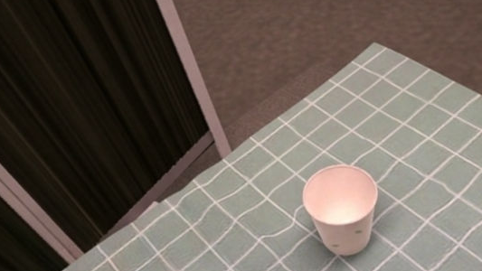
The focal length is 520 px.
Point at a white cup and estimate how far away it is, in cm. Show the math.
Pixel: (342, 198)
Endpoints: (329, 250), (345, 165)
Apparent size = sqrt((345 - 329)^2 + (250 - 165)^2) = 86 px
Physical size ≈ 9.2 cm
Depth = focal length * physical size / apparent size = 520 * 9.2 / 86 = 55.6 cm
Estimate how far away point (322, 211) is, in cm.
55.8
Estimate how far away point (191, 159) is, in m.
1.536
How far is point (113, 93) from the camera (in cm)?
123.3
